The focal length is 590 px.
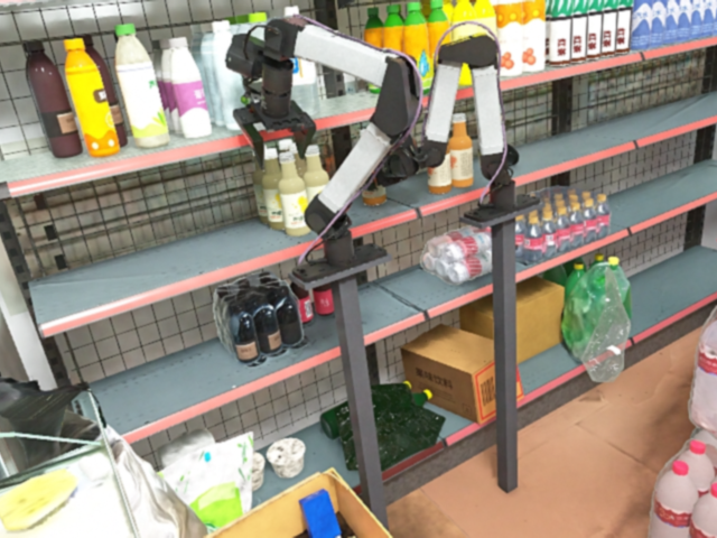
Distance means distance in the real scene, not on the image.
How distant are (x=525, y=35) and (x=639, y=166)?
48.64 inches

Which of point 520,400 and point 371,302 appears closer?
point 371,302

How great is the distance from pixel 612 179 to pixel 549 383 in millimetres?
1018

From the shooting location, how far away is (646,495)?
1713 mm

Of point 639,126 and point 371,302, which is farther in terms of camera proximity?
point 639,126

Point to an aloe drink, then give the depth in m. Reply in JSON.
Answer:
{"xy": [141, 104], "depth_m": 1.173}

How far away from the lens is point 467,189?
164.6 cm

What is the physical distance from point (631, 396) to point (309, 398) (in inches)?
45.67

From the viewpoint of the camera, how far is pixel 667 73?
2.48 metres

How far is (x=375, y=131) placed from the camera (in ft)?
3.49

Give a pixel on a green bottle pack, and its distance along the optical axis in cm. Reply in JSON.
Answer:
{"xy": [608, 294], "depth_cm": 200.7}

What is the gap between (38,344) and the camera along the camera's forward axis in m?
1.51

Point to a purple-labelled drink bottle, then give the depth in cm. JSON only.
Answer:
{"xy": [188, 114], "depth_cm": 124.3}

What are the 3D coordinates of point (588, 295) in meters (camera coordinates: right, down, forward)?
(0.806, 0.092, 2.061)

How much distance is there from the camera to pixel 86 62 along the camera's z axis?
112.4 centimetres

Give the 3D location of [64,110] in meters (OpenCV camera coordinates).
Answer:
(-0.586, -0.316, 1.192)

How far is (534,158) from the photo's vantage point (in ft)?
6.14

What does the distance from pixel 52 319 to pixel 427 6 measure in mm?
1219

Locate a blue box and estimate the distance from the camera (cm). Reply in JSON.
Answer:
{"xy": [323, 522], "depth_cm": 135.9}

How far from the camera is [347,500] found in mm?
1365

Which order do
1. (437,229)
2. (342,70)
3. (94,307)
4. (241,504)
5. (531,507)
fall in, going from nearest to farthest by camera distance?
(342,70), (94,307), (241,504), (531,507), (437,229)
